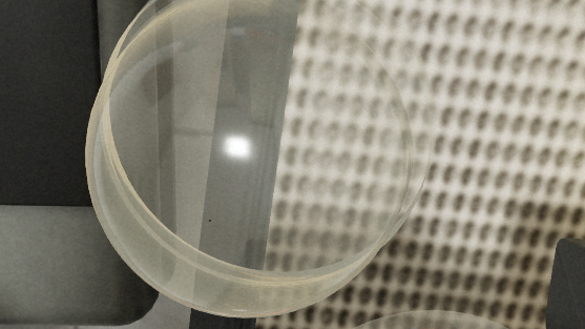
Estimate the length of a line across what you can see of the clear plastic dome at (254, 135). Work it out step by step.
Real span ≈ 6.1 cm
Opposite edges: (108, 62), (409, 213)
Span in pixels = √((409 − 108)² + (213 − 62)²) = 337 px
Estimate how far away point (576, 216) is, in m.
0.20
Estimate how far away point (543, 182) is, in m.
0.20
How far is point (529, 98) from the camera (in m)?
0.19
